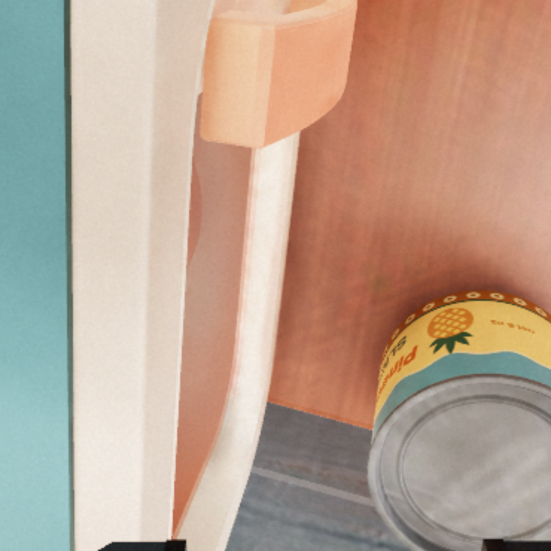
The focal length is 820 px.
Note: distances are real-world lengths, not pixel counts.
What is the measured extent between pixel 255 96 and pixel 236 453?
0.139 metres

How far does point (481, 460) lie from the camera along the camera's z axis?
22.3 centimetres

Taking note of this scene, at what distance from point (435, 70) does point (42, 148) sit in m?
0.160

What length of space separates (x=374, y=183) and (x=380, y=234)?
0.054 feet

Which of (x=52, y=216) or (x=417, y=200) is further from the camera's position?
(x=417, y=200)

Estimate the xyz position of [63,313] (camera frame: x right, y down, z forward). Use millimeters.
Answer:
(-28, 5, 109)

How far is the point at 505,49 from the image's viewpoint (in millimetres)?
230

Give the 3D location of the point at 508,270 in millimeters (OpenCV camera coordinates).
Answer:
(72, -2, 255)

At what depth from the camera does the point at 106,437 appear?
0.116m

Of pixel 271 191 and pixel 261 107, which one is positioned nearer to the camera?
pixel 261 107

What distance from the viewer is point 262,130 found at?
0.123 m

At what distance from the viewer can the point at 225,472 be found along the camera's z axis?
227mm

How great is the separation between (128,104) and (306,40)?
0.042m

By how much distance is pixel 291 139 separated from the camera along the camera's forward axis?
227 millimetres

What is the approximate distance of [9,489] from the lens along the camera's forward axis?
0.403ft

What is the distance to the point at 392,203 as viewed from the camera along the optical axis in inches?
9.96

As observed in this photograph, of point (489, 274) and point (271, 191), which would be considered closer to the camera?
point (271, 191)

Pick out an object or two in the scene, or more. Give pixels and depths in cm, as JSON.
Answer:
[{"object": "pineapple can", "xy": [517, 459], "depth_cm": 22.1}]
